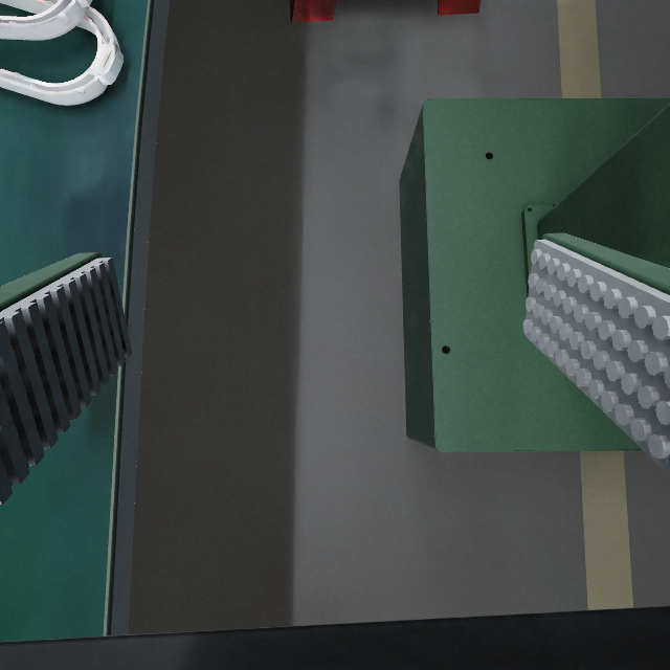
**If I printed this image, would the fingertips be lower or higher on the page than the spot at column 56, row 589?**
higher

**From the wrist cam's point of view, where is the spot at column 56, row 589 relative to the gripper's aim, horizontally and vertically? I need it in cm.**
14.6cm to the left, 19.5cm down

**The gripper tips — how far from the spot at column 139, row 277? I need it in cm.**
22.7cm

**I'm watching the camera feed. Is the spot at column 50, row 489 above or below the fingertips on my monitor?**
below

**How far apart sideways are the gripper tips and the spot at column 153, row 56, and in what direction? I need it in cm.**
11.0cm to the left

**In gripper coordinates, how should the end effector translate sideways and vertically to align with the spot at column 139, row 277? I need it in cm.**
11.5cm to the left, 5.0cm down

